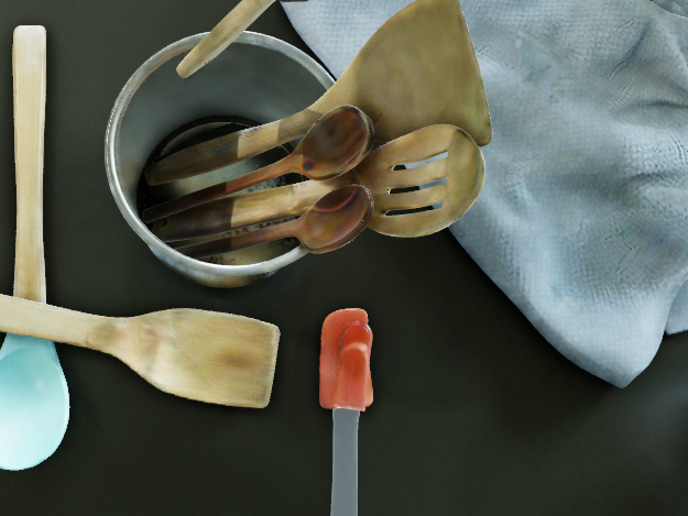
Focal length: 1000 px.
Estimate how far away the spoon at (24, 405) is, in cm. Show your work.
True size ≈ 8.6 cm
Opposite edges: (8, 469), (41, 339)
Apparent size = √((41 − 8)² + (469 − 339)²) = 134 px
Depth = focal length × true size ÷ apparent size = 1000 × 8.6 ÷ 134 = 64.2 cm
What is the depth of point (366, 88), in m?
0.568
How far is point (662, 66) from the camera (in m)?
0.788
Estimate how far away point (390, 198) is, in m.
0.549
